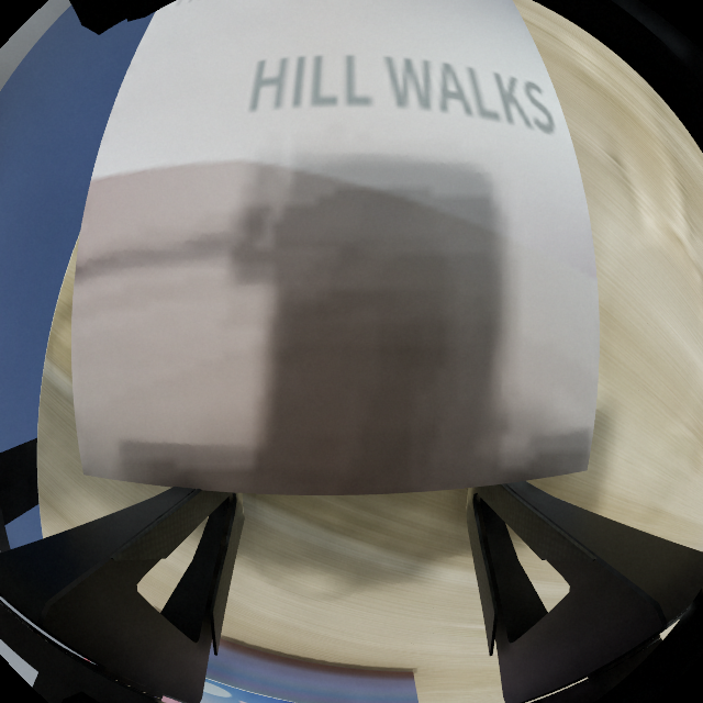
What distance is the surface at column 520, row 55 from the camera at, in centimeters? ~6.3 centimeters.
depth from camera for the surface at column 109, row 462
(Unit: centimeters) ~6.6 centimeters.
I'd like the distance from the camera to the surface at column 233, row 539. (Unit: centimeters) ~8.1 centimeters.
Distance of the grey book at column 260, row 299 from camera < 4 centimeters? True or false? False.
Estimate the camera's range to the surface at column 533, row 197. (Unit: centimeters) ~6.7 centimeters.
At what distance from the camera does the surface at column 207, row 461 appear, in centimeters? ~6.9 centimeters.
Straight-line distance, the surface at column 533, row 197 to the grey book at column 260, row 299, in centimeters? ~7.3 centimeters.
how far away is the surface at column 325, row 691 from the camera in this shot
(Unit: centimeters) ~9.6 centimeters.
